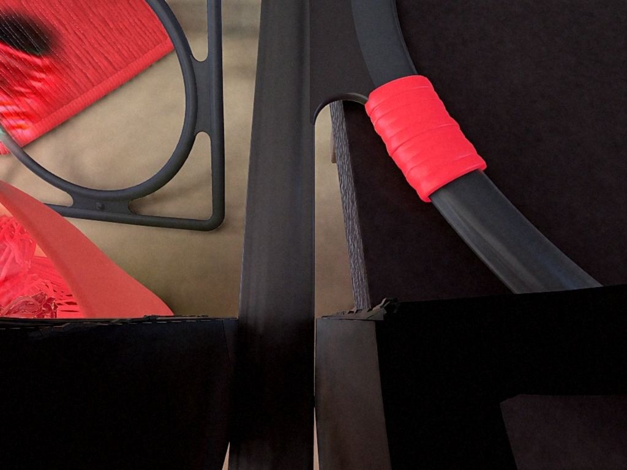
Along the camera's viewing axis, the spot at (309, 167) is 0.085m out.
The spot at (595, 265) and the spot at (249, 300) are 0.087m apart.
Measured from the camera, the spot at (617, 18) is 0.115m away.
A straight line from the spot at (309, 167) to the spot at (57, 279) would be 0.365m long.
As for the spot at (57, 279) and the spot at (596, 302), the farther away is the spot at (57, 279).
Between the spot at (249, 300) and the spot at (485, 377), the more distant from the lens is the spot at (249, 300).
